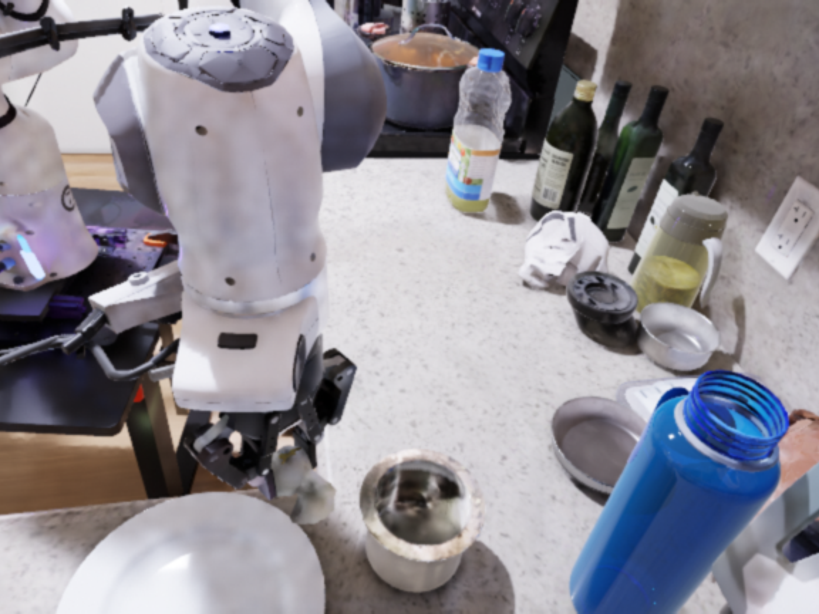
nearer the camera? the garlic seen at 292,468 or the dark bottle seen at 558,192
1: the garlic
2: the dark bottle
1
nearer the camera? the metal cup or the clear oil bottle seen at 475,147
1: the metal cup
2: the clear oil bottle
1
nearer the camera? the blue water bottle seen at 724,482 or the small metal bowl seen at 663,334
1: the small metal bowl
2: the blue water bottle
2
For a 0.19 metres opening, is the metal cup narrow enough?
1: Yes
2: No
1
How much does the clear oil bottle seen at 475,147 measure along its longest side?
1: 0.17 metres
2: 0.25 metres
2
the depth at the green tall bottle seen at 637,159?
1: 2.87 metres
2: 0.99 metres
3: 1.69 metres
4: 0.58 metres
2
